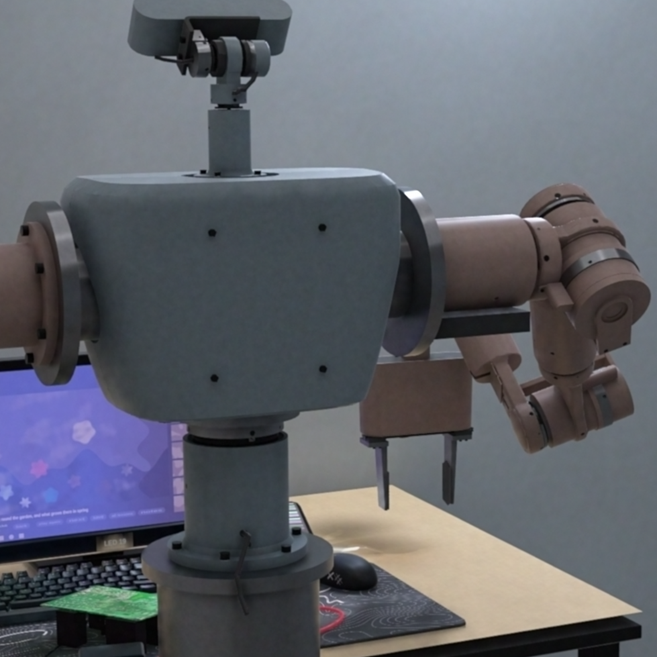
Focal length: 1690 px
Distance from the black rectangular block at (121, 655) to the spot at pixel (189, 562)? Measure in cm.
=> 39
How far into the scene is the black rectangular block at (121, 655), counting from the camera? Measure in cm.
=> 193
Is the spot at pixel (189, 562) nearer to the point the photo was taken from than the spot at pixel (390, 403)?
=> Yes.
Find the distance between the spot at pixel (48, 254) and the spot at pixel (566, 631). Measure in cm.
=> 96
